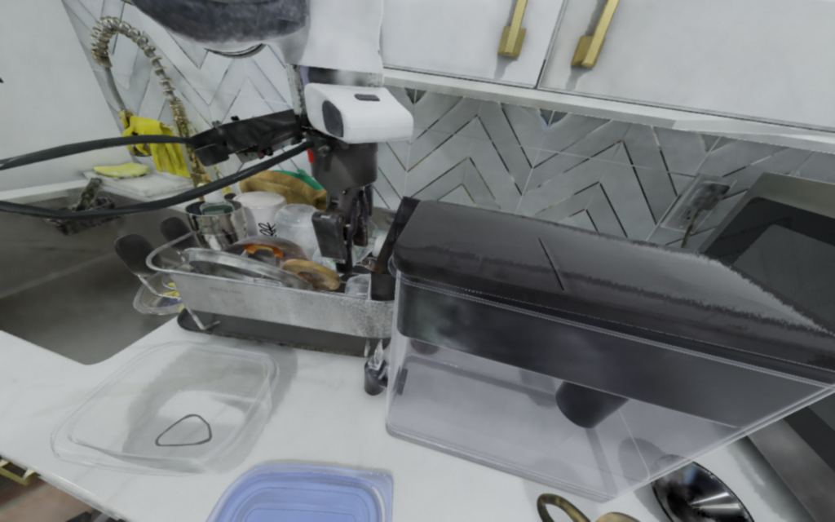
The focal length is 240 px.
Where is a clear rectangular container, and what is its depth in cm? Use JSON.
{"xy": [125, 409], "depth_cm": 25.5}
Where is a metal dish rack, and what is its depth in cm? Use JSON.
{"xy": [229, 296], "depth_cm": 31.3}
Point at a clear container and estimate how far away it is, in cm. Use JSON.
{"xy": [659, 387], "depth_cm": 16.7}
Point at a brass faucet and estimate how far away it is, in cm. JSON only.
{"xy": [181, 121], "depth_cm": 62.3}
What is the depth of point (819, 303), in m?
0.30
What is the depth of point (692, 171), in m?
0.49
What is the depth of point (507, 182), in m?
0.59
